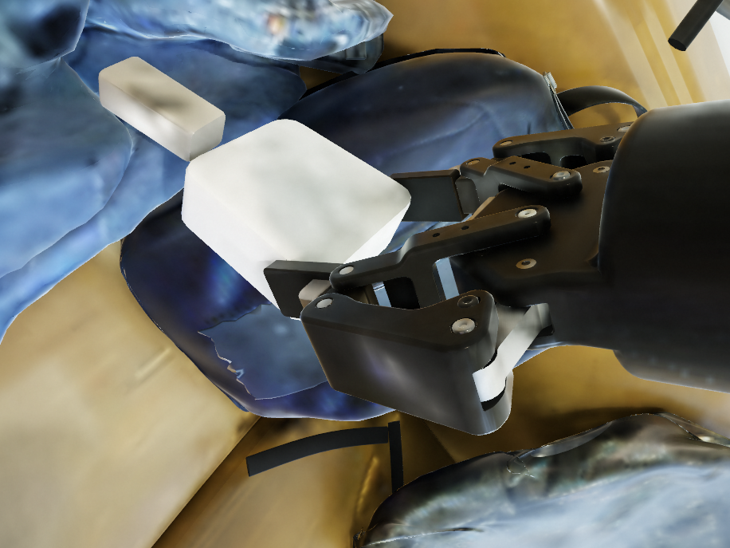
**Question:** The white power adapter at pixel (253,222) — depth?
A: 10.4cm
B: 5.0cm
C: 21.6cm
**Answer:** C

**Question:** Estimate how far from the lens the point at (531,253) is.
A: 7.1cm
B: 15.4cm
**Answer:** B

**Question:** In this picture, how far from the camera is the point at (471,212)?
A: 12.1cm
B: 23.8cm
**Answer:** B

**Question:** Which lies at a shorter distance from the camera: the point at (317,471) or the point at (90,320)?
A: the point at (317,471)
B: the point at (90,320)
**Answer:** B

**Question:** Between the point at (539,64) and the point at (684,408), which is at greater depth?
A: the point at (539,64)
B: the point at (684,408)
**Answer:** B

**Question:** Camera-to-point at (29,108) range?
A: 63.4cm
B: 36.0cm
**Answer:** B

